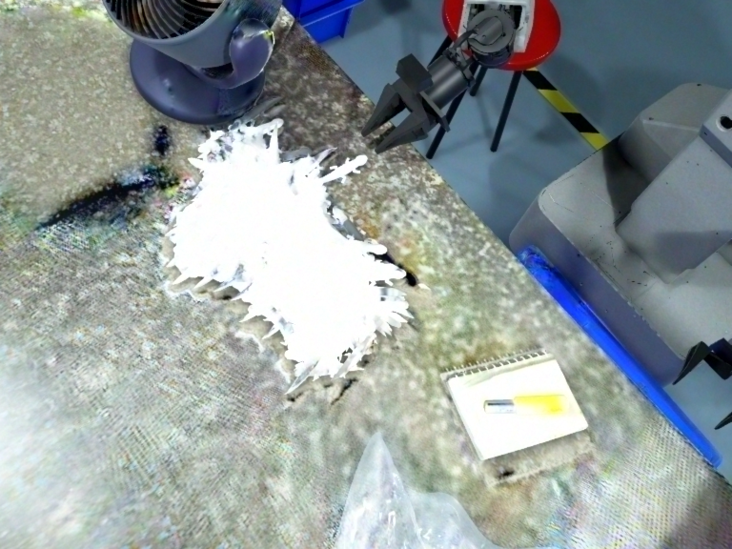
- the spot at (584, 119) observed depth (cm): 227.2
- 3D distance between the spot at (432, 100) and the white notepad at (545, 370) (cm): 39.1
- the white notepad at (545, 370) depth value (cm): 106.2
- measured depth of the spot at (701, 87) (cm): 188.5
- the spot at (726, 198)/the spot at (356, 318) farther from lens: spot at (726, 198)
- estimated depth of the spot at (261, 146) (cm): 113.2
- the spot at (261, 146) distance from the spot at (356, 318) (cm): 28.0
- viewer distance to the spot at (432, 100) (cm): 112.6
